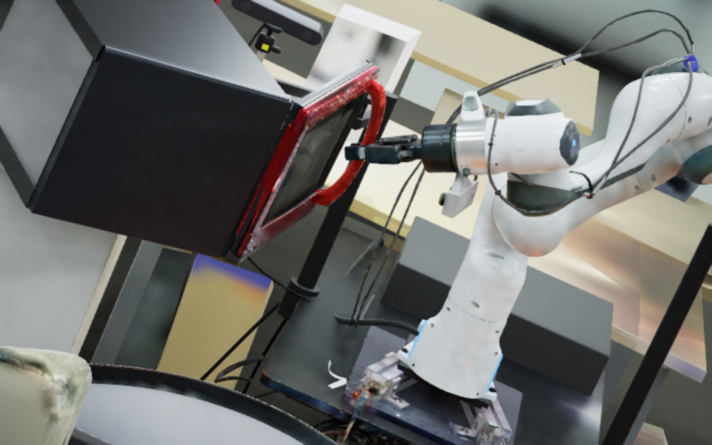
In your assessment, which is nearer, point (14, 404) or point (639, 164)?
point (14, 404)

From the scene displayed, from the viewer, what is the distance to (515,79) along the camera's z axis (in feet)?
14.495

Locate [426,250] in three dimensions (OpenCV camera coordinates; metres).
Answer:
(0.138, 0.055, 5.059)

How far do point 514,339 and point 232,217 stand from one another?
1298 millimetres

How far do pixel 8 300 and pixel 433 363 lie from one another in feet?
2.942

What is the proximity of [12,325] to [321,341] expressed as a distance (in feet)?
2.939

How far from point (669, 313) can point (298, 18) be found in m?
0.831

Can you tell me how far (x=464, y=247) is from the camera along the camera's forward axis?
5.182m

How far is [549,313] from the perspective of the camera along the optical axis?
500.7 cm

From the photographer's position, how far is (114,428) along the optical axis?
11.570ft

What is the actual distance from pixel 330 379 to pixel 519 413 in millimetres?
420

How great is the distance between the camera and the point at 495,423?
4.410 m

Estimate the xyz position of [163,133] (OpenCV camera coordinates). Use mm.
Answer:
(-268, -124, 3628)

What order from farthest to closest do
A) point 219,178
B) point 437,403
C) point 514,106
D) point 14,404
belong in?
point 437,403 → point 514,106 → point 219,178 → point 14,404

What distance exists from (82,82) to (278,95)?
0.290 metres

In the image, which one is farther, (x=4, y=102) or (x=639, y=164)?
(x=639, y=164)

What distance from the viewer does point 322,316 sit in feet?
15.529

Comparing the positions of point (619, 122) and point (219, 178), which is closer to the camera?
point (219, 178)

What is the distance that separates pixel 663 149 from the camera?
4.340 metres

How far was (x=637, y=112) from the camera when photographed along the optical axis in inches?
162.27

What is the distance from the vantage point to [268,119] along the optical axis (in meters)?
3.681

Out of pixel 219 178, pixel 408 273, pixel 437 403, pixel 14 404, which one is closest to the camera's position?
pixel 14 404

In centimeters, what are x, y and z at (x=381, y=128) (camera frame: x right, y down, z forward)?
(4.6, -17.1, 472.5)
